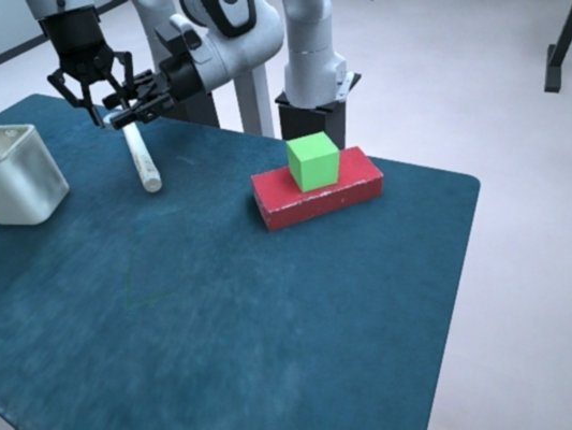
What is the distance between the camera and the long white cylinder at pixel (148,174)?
795 millimetres.

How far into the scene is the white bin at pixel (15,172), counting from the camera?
690 millimetres.

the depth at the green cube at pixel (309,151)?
660 millimetres.

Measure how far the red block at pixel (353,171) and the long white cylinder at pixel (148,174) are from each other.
431 millimetres.

